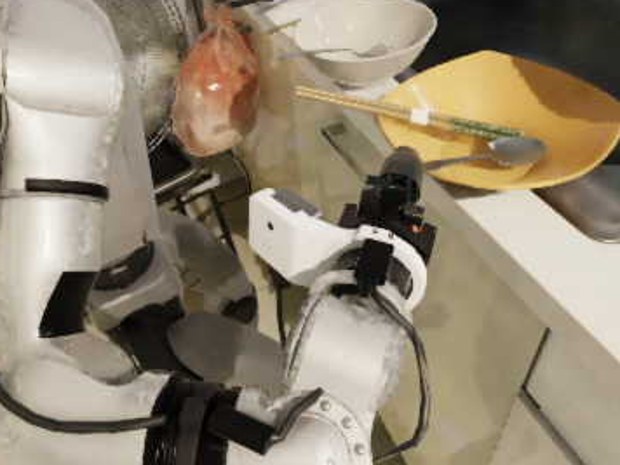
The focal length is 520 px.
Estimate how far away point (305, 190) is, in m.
1.057
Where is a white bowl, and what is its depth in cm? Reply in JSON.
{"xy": [317, 28], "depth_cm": 68.7}
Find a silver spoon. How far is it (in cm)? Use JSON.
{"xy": [516, 157], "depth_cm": 49.2}
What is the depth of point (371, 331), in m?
0.253
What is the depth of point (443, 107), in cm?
54.6
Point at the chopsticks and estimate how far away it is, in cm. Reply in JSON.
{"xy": [397, 114], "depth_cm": 49.4}
